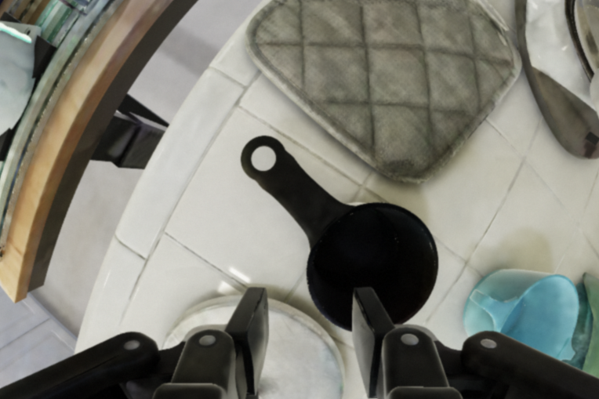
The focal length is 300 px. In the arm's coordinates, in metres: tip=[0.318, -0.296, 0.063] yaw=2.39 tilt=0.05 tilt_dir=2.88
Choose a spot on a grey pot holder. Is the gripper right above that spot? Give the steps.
Grey pot holder: pixel (405, 95)
Spot straight below the gripper: (303, 248)
Gap right in the image ≈ 0.075 m
Gap up in the image ≈ 0.114 m
Image right, in the arm's axes = (cos(yaw), sin(yaw)) = (cos(2.39), sin(2.39)) = (-0.731, 0.683)
Image up, in the arm's axes = (-sin(yaw), cos(yaw)) = (-0.683, -0.731)
Move = gap right × image right + gap up × image up = 0.075 × (-0.731, 0.683) + 0.114 × (-0.683, -0.731) = (-0.133, -0.032) m
Target = tip + move = (0.318, -0.296) + (-0.133, -0.032) = (0.185, -0.328) m
Distance to move = √((-0.133)² + (-0.032)²) = 0.137 m
Lined up (within 0.02 m)? 0.137 ≥ 0.02, so no
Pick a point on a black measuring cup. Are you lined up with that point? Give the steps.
Black measuring cup: pixel (406, 258)
Spot straight below the gripper: (303, 248)
Gap right in the image ≈ 0.073 m
Gap up in the image ≈ -0.005 m
Image right, in the arm's axes = (cos(yaw), sin(yaw)) = (cos(2.39), sin(2.39)) = (-0.731, 0.683)
Image up, in the arm's axes = (-sin(yaw), cos(yaw)) = (-0.683, -0.731)
Move = gap right × image right + gap up × image up = 0.073 × (-0.731, 0.683) + (-0.005) × (-0.683, -0.731) = (-0.050, 0.054) m
Target = tip + move = (0.318, -0.296) + (-0.050, 0.054) = (0.268, -0.242) m
Distance to move = √((-0.050)² + 0.054²) = 0.074 m
Lined up (within 0.02 m)? 0.074 ≥ 0.02, so no
